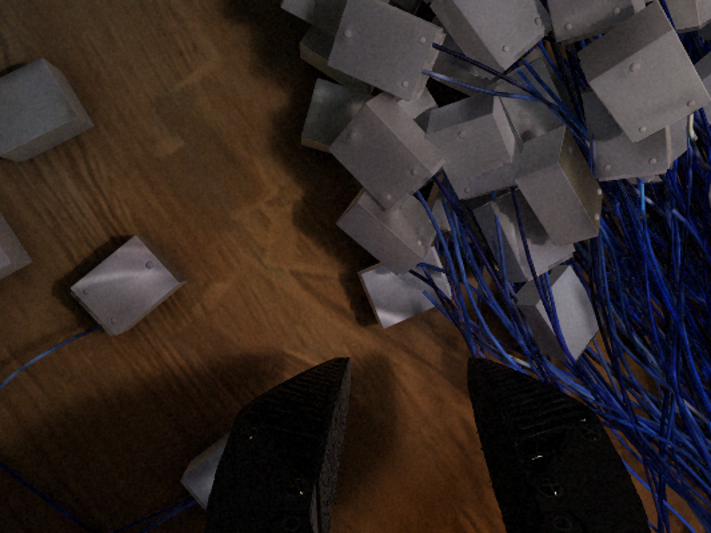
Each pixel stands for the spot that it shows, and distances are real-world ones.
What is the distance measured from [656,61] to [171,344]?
8.03 inches

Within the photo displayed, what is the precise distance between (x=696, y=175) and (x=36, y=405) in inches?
11.37

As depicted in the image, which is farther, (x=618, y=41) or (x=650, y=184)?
(x=650, y=184)

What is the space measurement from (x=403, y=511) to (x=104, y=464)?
13.0 centimetres

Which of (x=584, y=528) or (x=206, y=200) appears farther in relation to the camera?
(x=206, y=200)

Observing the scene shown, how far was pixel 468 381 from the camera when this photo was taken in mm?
185

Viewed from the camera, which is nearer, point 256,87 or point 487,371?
point 487,371

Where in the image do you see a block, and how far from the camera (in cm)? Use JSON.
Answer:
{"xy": [400, 155], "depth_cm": 17.9}

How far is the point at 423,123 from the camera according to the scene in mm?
201

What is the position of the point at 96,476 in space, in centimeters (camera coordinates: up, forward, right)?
(-8.8, 22.7, -10.8)

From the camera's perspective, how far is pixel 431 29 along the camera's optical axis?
17.0cm

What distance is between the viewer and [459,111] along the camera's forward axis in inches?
7.25

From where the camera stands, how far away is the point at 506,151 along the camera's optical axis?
182 mm

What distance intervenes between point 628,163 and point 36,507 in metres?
0.269

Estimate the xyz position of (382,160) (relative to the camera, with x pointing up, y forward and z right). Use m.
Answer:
(0.037, 0.184, 0.009)

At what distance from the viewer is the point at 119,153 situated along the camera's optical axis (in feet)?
0.730

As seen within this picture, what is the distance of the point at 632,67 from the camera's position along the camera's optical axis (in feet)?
0.481

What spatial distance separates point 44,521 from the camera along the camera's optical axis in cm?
22.6
